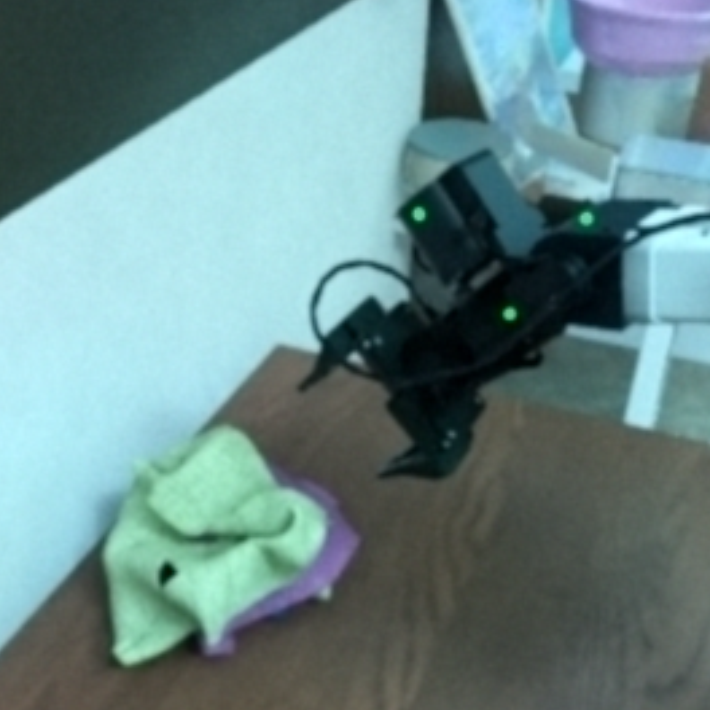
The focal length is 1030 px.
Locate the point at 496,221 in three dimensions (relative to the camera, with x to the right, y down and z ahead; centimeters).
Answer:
(8.7, -7.8, 66.0)

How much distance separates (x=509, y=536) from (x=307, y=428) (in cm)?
27.6

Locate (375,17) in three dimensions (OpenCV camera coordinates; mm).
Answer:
(26, -427, 1439)

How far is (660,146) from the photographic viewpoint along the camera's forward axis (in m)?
1.764

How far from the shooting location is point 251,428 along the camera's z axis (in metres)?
1.170

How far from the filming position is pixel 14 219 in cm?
80.2

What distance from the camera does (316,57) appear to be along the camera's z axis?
1.281 metres

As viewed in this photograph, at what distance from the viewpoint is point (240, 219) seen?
1.171 meters

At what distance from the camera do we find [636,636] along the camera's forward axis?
35.60 inches

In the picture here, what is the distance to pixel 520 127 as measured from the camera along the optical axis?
1652 mm

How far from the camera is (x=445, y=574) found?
0.969 meters
